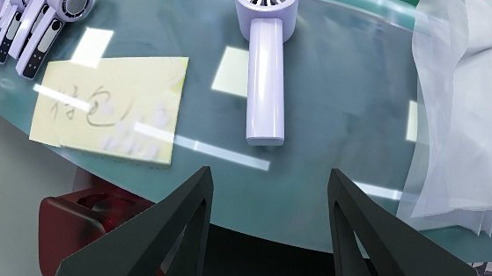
For this image, determine the depth of the yellow paper note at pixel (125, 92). Answer in millimetres. Just the number. -> 225
Given the gripper's current pointing direction, how far ahead of the fingertips is the spot at pixel (52, 33) (millimetres)? Just the number. -> 172
Would the hand remain short of the spot at pixel (322, 221) following a 28 millimetres forward move along its axis? True or false? -> True.
